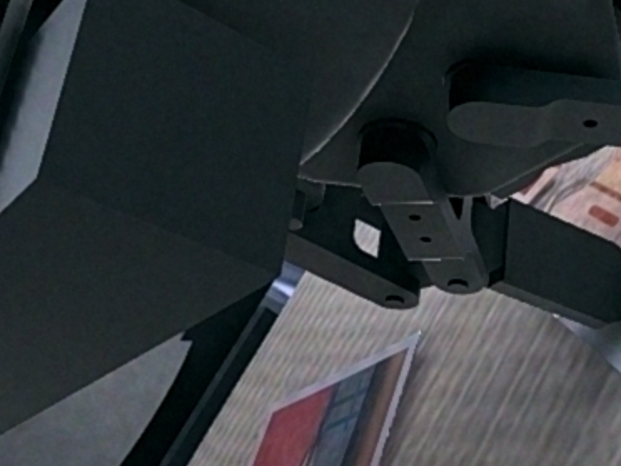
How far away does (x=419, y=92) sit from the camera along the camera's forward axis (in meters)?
0.20

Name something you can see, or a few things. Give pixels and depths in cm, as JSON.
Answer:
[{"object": "postcard", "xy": [348, 425], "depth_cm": 36.7}]

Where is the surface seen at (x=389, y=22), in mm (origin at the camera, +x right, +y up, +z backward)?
(11, 29, -161)

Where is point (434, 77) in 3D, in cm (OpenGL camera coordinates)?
(2.1, 2.6, -19.3)

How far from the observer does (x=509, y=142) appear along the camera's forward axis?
0.627 feet

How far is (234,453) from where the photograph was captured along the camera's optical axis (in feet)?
1.46

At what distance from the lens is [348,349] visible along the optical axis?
414 mm

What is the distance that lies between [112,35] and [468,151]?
0.355 ft

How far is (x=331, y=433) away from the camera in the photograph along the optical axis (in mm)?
373

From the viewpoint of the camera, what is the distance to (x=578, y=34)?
177 mm

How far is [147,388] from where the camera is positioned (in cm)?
50.6

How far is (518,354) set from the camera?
0.31 metres
